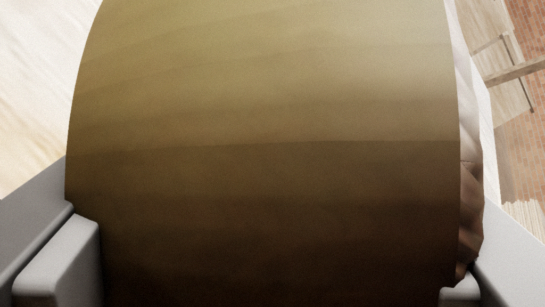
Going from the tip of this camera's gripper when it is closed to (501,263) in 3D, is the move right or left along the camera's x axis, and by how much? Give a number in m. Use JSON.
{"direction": "right", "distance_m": 0.020}

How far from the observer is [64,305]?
0.095 feet

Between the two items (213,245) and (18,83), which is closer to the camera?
(213,245)

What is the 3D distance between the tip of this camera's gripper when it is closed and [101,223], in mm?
34

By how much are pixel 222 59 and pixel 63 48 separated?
177mm

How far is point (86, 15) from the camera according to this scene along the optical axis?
0.617 ft

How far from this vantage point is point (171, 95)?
0.106 feet

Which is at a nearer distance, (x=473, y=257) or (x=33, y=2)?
(x=473, y=257)

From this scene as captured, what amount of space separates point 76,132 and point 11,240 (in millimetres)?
11

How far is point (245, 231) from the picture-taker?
0.030 meters

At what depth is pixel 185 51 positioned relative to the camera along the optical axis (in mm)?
33

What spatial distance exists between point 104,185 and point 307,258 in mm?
20

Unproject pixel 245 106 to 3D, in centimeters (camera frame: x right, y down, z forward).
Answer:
(-0.2, -0.4, 3.0)

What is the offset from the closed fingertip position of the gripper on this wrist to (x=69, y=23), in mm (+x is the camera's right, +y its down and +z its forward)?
(-96, -71, 115)

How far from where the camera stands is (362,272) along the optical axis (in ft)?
0.093

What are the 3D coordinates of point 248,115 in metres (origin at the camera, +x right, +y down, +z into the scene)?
(-0.002, -0.003, 0.030)

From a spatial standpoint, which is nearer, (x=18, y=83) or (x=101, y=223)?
(x=101, y=223)

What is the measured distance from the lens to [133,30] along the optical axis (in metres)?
0.037

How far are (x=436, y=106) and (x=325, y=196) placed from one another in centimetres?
1.1

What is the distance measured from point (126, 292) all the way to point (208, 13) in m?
0.027

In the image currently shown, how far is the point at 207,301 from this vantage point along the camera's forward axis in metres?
0.032

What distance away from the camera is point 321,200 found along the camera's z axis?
0.028 m

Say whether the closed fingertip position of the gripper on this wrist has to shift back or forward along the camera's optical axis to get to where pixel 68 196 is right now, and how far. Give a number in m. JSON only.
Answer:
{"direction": "back", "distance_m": 0.030}

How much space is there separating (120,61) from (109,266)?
0.020 metres

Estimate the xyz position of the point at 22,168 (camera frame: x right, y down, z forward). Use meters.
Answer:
(-0.100, 0.006, 0.149)
